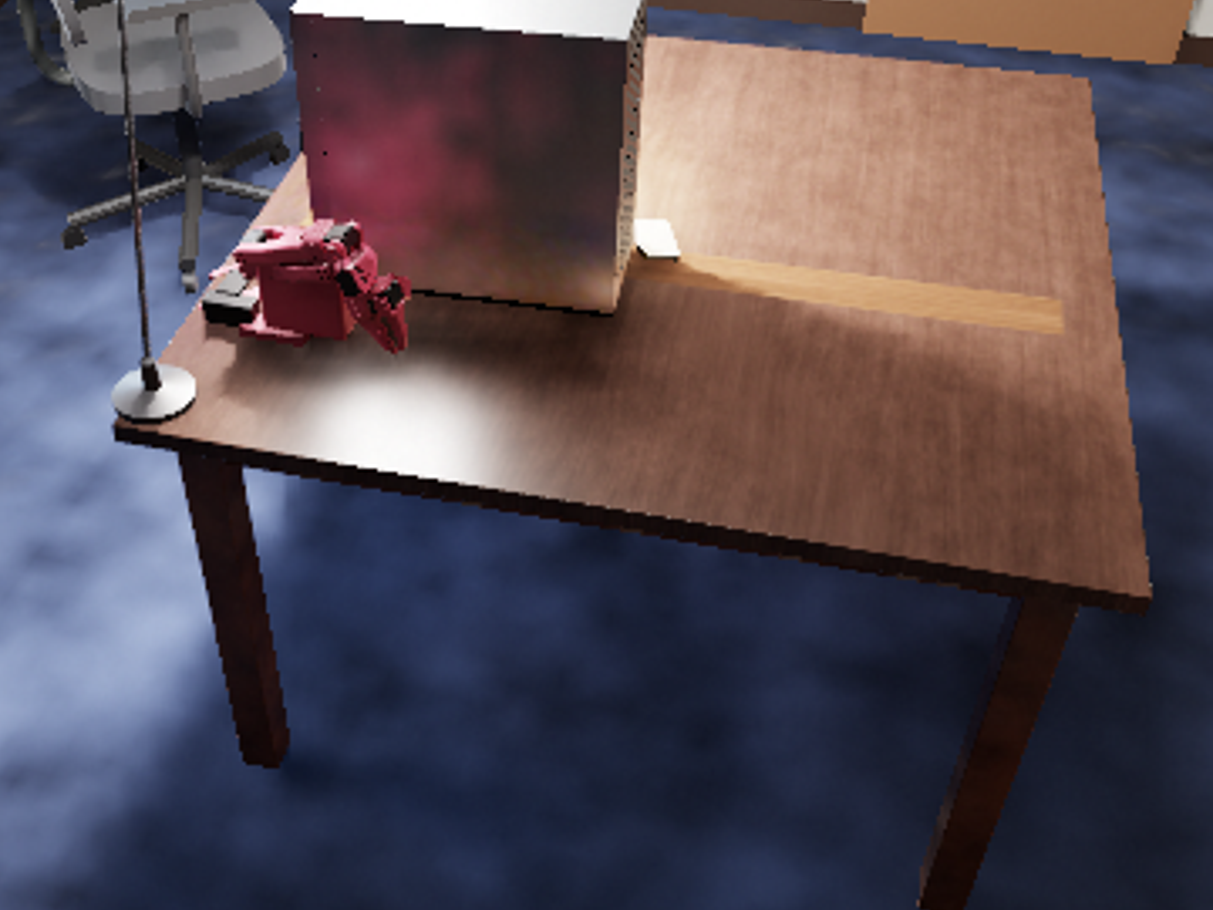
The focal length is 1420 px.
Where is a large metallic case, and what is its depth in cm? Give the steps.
Position in the image: (416, 58)
Opposite edges: (300, 121), (639, 147)
Apparent span = √((639 - 300)² + (147 - 121)²) = 340 px
True span ≈ 42.9 cm
Depth = focal length · true span / apparent span = 1420 · 42.9 / 340 = 179.2 cm
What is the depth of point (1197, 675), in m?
2.339
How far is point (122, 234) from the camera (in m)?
3.425
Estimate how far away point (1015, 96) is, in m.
2.312
